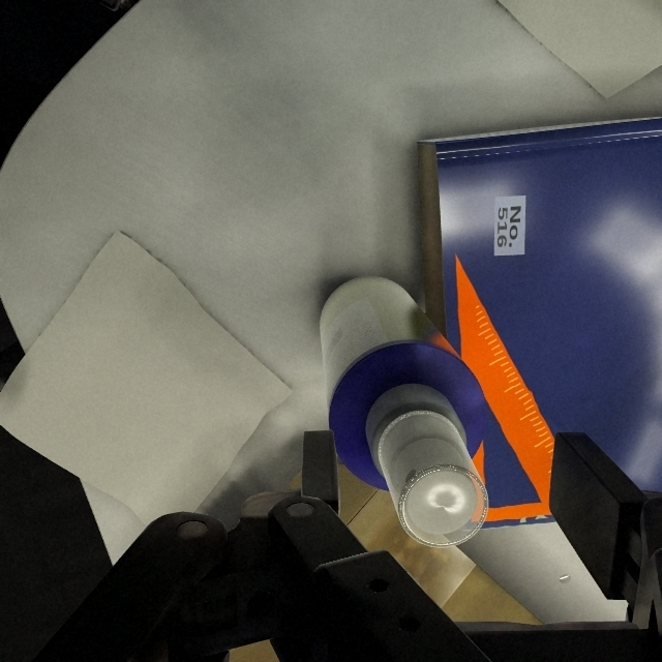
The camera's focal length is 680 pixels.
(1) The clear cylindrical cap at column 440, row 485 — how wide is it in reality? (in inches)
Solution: 0.9
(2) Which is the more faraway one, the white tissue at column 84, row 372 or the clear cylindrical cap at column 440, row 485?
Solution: white tissue
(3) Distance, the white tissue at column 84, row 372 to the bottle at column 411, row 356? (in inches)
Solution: 8.1
